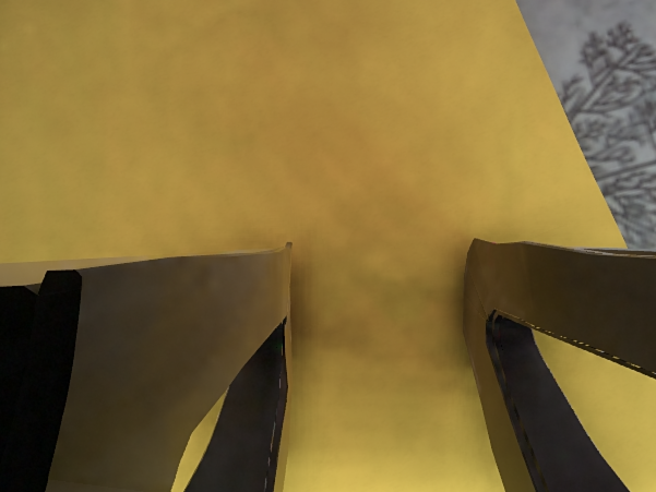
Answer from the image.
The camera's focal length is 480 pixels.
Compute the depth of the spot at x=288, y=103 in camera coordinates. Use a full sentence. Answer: The estimated depth of the spot at x=288, y=103 from the camera is 88 millimeters.
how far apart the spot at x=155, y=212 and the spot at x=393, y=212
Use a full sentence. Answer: In the real scene, the spot at x=155, y=212 and the spot at x=393, y=212 are separated by 43 millimeters, point to point.
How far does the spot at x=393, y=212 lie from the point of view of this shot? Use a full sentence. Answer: The depth of the spot at x=393, y=212 is 86 millimeters.
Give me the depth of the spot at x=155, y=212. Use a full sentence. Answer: The range from the camera to the spot at x=155, y=212 is 88 millimeters.
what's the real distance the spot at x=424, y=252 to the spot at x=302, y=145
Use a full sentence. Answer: The 3D distance between the spot at x=424, y=252 and the spot at x=302, y=145 comes to 29 millimeters.
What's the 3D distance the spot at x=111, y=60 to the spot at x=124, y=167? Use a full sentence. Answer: The actual distance between the spot at x=111, y=60 and the spot at x=124, y=167 is close to 20 millimeters.
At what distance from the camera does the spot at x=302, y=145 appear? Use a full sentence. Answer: Judging by eye, the spot at x=302, y=145 is 88 millimeters from the camera.
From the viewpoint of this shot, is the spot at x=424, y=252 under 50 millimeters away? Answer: No.
